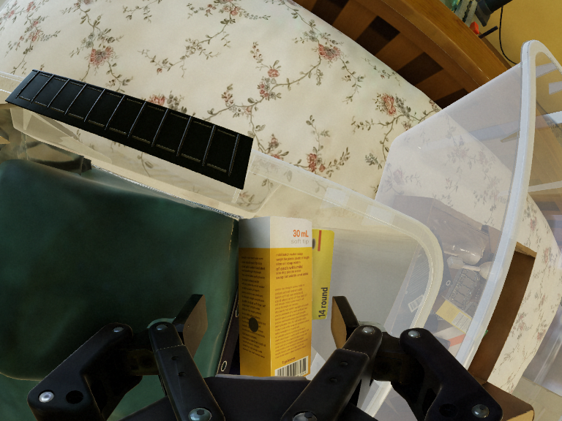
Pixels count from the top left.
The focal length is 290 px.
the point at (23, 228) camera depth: 86 mm
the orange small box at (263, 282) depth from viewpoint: 209 mm
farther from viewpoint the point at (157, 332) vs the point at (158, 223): the point at (158, 223)
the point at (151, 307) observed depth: 133 mm
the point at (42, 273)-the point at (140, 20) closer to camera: the point at (42, 273)
